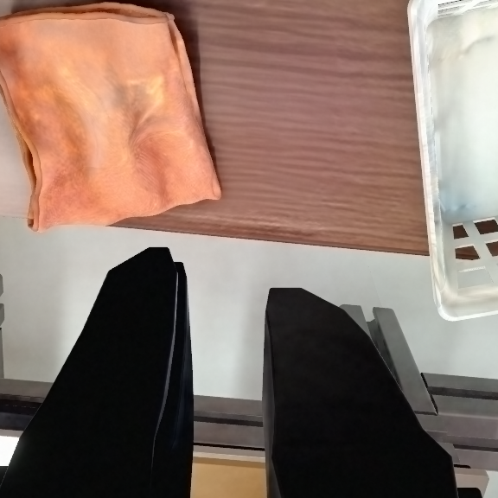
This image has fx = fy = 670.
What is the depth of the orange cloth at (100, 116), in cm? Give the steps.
Actual size ~ 10.3 cm
Edges: (74, 6), (125, 217)
Apparent size = sqrt((125 - 74)**2 + (217 - 6)**2) = 217 px
Distance = focal length * actual size / apparent size = 670 * 10.3 / 217 = 31.8 cm
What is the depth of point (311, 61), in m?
0.326
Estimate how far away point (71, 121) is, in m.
0.324
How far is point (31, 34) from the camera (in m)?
0.308
